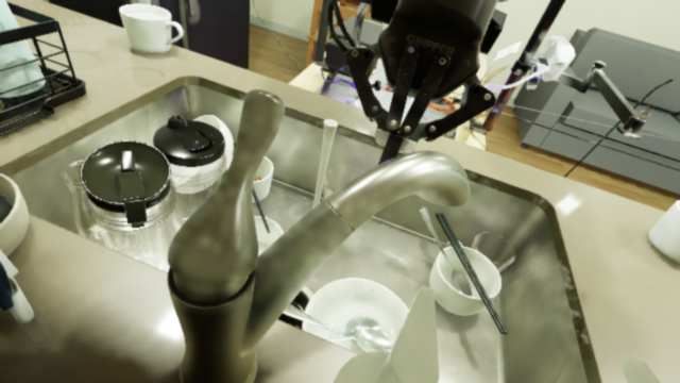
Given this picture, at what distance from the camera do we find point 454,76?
0.883 feet

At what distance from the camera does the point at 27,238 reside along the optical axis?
34.8 centimetres

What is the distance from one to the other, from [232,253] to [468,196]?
0.687 ft

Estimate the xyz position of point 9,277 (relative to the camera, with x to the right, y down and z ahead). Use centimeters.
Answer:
(-26.5, 6.8, 27.3)

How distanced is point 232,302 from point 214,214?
0.05 meters

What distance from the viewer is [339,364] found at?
0.32 meters

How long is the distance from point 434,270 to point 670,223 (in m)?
0.36

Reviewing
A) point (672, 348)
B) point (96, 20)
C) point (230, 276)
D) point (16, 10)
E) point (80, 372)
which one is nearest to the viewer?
point (230, 276)

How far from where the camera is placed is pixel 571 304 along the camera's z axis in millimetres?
446

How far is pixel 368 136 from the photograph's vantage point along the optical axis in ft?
2.09

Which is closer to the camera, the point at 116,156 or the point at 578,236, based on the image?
the point at 116,156

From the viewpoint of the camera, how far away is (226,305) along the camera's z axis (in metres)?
0.19

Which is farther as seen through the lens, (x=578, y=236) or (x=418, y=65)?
(x=578, y=236)

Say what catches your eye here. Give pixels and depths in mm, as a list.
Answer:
- faucet [249,315]: 231 mm
- black dish rack [30,107]: 497 mm

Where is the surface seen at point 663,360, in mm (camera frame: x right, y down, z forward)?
(370, 193, 391)

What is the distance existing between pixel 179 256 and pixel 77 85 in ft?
1.71

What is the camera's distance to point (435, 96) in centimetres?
27.3

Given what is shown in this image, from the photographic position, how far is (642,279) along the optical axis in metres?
0.49
